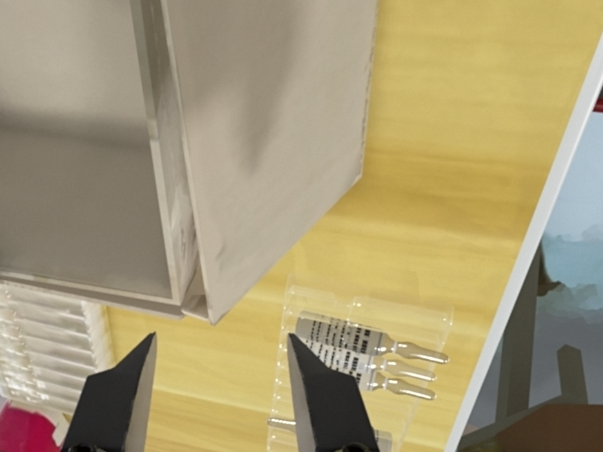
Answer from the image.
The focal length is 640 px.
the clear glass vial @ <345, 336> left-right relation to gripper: right
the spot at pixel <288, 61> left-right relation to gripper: right
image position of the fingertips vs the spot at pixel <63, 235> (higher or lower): lower
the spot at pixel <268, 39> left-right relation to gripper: right
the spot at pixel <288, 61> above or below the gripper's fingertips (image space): above
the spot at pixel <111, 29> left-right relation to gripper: left
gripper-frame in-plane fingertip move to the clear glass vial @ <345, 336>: right by 74 mm; down by 104 mm
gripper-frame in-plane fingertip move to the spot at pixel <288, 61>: right by 22 mm; up by 70 mm
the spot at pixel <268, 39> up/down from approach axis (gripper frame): up by 78 mm
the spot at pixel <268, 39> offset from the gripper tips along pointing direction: 51 mm
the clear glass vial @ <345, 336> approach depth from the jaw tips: 186 mm
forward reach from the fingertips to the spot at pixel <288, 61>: 63 mm
